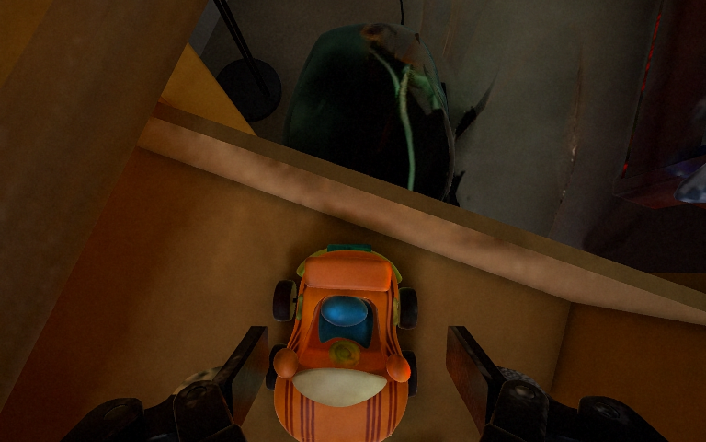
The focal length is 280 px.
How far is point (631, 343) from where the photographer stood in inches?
6.50

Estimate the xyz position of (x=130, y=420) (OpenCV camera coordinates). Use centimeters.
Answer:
(-5.8, 5.2, 7.3)

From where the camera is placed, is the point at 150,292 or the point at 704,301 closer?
the point at 704,301

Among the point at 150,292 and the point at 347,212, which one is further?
the point at 150,292

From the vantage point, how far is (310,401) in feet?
0.487

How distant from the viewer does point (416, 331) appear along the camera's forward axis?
0.210 metres

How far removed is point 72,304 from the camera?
0.691ft

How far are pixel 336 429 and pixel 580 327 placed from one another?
0.183 meters

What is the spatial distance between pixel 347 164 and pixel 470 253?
0.304 metres

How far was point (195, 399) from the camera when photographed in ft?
0.263

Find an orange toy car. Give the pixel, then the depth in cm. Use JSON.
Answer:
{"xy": [347, 290], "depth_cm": 16.3}

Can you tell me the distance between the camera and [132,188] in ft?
0.735

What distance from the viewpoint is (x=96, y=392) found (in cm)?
20.2

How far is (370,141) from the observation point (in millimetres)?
430

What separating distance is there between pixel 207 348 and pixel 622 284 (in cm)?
24.6

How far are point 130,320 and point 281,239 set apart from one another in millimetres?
125

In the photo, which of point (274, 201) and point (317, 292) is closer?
point (317, 292)

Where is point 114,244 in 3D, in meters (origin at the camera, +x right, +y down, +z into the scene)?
(-0.184, 0.018, 0.217)
